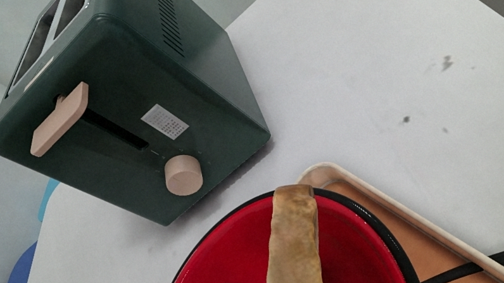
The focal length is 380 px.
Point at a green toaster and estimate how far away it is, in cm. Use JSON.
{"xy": [128, 90], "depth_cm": 24.9}
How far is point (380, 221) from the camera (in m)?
0.16
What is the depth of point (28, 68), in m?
0.30
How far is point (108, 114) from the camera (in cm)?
25.5
